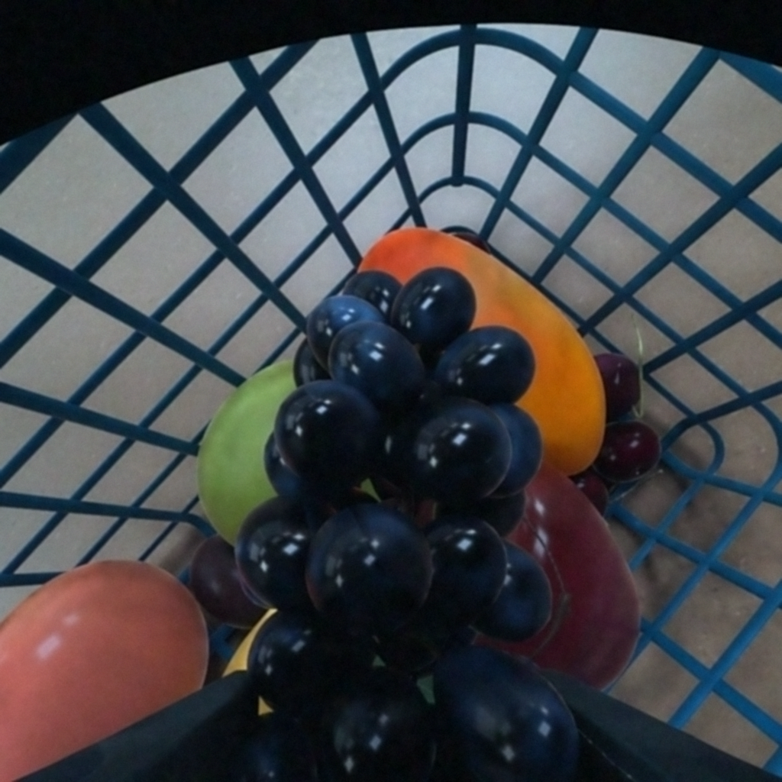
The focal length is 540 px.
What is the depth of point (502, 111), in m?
0.250
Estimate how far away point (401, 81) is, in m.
0.253
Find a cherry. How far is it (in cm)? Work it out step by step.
Location: (641, 448)
Edges: (593, 467), (655, 432)
Apparent span = sqrt((655 - 593)**2 + (467 - 432)**2) = 71 px
Physical span ~ 2.7 cm
Distance = focal length * physical span / apparent span = 540 * 2.7 / 71 = 20.5 cm
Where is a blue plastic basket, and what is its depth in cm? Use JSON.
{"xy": [104, 119], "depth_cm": 10.4}
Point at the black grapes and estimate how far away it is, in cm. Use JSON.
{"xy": [346, 722], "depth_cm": 7.2}
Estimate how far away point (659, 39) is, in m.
0.250
